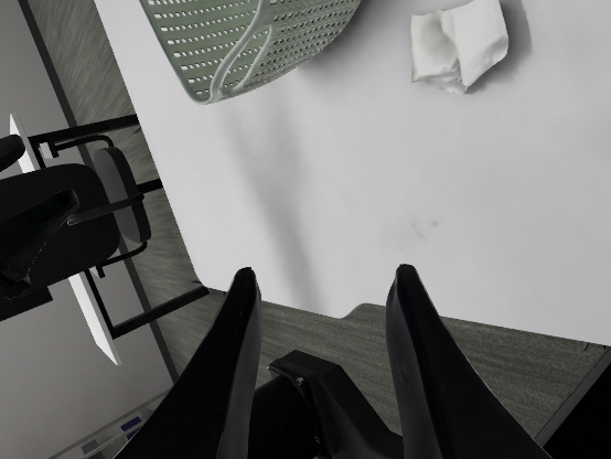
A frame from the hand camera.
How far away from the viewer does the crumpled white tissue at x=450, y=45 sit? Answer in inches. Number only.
9.8

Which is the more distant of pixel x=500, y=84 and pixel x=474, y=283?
pixel x=474, y=283

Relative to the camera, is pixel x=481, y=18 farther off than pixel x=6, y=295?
No

